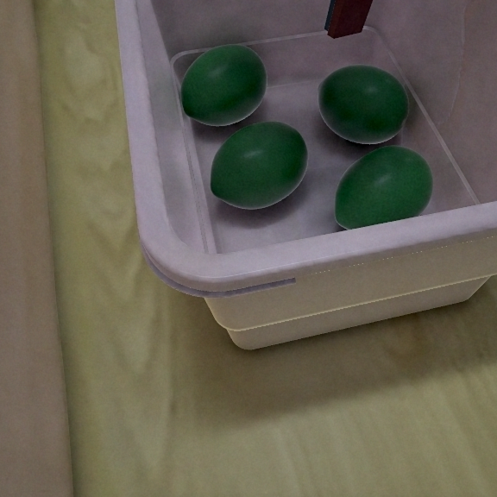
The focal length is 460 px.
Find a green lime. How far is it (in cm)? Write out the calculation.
Position in the image: (269, 146)
Edge pixels: (211, 165), (307, 165)
Size in pixels = 307 − 211 = 96 px
Real size ≈ 6.6 cm
Distance from the camera = focal length × real size / size in pixels = 460 × 6.6 / 96 = 31.6 cm
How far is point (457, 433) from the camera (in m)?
0.261
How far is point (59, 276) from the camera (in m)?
0.313
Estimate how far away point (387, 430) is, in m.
0.262
